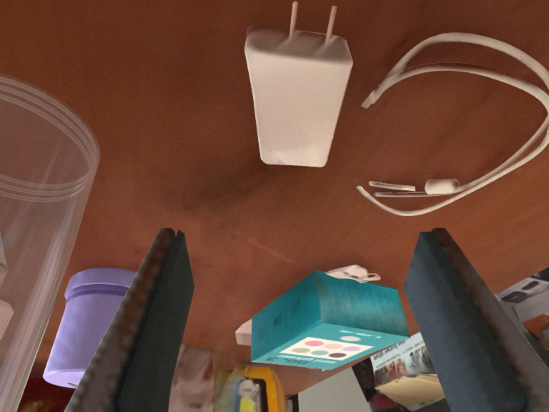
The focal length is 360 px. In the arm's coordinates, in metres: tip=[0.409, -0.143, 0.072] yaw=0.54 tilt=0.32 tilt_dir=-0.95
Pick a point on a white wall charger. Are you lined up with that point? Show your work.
White wall charger: pixel (307, 110)
Spot straight below the gripper: (288, 103)
Gap right in the picture ≈ 0.007 m
Gap up in the picture ≈ -0.003 m
Picture right, in the arm's axes = (cos(yaw), sin(yaw)) = (cos(0.54), sin(0.54)) = (0.858, 0.514)
Picture up, in the arm's axes = (-sin(yaw), cos(yaw)) = (-0.514, 0.858)
Move = gap right * picture right + gap up * picture up = 0.007 * (0.858, 0.514) + (-0.003) * (-0.514, 0.858) = (0.008, 0.001) m
Target = tip + move = (0.409, -0.143) + (0.008, 0.001) = (0.417, -0.142) m
Distance to move = sqrt(0.008^2 + 0.001^2) = 0.008 m
Lined up (within 0.02 m)? 0.008 < 0.02, so yes
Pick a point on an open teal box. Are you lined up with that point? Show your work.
Open teal box: pixel (303, 330)
Spot straight below the gripper: (288, 103)
Gap right in the picture ≈ 0.017 m
Gap up in the picture ≈ -0.211 m
Picture right, in the arm's axes = (cos(yaw), sin(yaw)) = (cos(0.54), sin(0.54)) = (0.858, 0.514)
Picture up, in the arm's axes = (-sin(yaw), cos(yaw)) = (-0.514, 0.858)
Move = gap right * picture right + gap up * picture up = 0.017 * (0.858, 0.514) + (-0.211) * (-0.514, 0.858) = (0.123, -0.172) m
Target = tip + move = (0.409, -0.143) + (0.123, -0.172) = (0.532, -0.315) m
Distance to move = sqrt(0.123^2 + (-0.172)^2) = 0.211 m
Lined up (within 0.02 m)? 0.211 >= 0.02, so no
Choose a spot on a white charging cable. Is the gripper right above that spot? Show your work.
White charging cable: pixel (517, 81)
Spot straight below the gripper: (288, 103)
Gap right in the picture ≈ 0.096 m
Gap up in the picture ≈ -0.002 m
Picture right, in the arm's axes = (cos(yaw), sin(yaw)) = (cos(0.54), sin(0.54)) = (0.858, 0.514)
Picture up, in the arm's axes = (-sin(yaw), cos(yaw)) = (-0.514, 0.858)
Move = gap right * picture right + gap up * picture up = 0.096 * (0.858, 0.514) + (-0.002) * (-0.514, 0.858) = (0.083, 0.048) m
Target = tip + move = (0.409, -0.143) + (0.083, 0.048) = (0.492, -0.095) m
Distance to move = sqrt(0.083^2 + 0.048^2) = 0.096 m
Lined up (within 0.02 m)? 0.096 >= 0.02, so no
